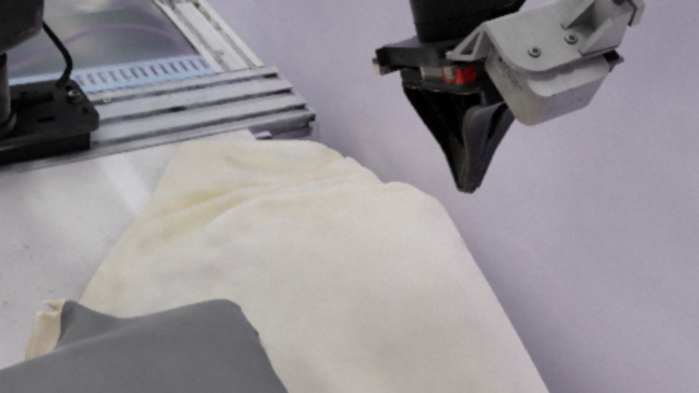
Q: Range to pixel (152, 217) in inches? No need to be exact. Just the number.
A: 28
Q: depth check: pixel (189, 3) beyond pixel (469, 260)?
A: yes
Q: Let me know how far beyond pixel (305, 356) pixel (164, 234) sits along the viewing direction. [inches] No need to be exact. Just the number.
A: 6
Q: Estimate, in the real 3D scene, the distance from pixel (305, 356) to pixel (469, 260). [inches] No need to be exact. Just the number.
A: 6
Q: How far off is pixel (2, 151) from pixel (152, 217) in inches? No need to be exact. Just the number.
A: 6
Q: I'm wondering how far pixel (189, 3) is from pixel (164, 234). [inches] No need to be exact. Just the number.
A: 17
Q: Is pixel (24, 251) less than 57 inches out from the lens?
A: yes
